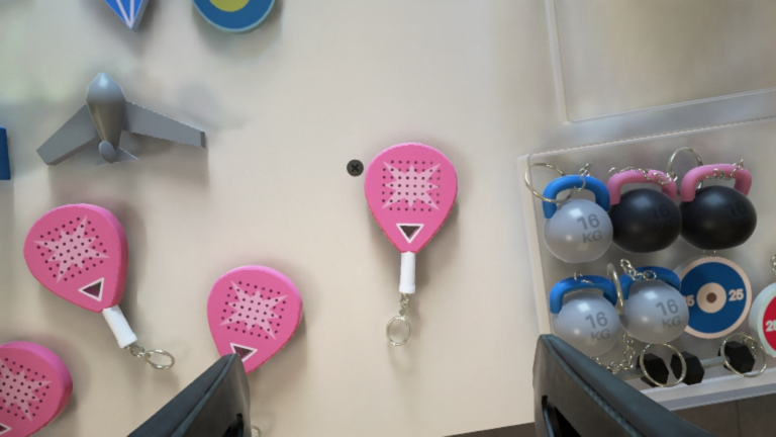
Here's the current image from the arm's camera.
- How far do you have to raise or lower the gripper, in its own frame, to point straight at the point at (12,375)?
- The point at (12,375) is 84 millimetres down.
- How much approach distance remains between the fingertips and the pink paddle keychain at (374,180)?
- 120 millimetres along the approach axis.
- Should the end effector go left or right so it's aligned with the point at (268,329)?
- Should be left.
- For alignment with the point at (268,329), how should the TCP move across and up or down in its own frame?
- Move 52 millimetres left and 69 millimetres down.
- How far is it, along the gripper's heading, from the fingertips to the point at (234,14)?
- 154 millimetres in the pointing direction.
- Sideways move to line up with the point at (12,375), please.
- Roughly 168 millimetres left.
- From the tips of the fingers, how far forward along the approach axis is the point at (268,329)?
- 94 millimetres from the fingertips.
